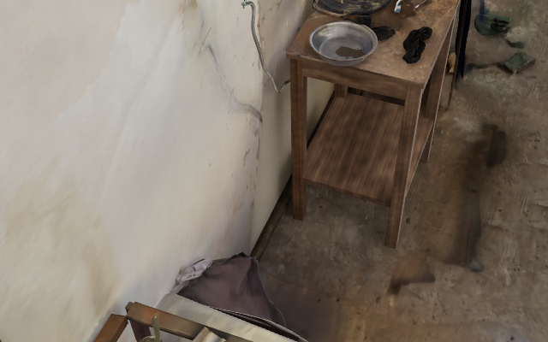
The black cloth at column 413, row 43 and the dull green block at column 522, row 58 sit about 4.3 feet from each other.
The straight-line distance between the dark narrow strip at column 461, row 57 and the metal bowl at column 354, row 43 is 2.9 feet.
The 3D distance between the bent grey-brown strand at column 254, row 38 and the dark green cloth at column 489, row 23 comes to 6.3 feet.
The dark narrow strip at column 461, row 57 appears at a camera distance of 8.9 feet.
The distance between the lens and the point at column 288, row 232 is 8.2 feet.
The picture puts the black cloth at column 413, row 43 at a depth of 6.4 feet.
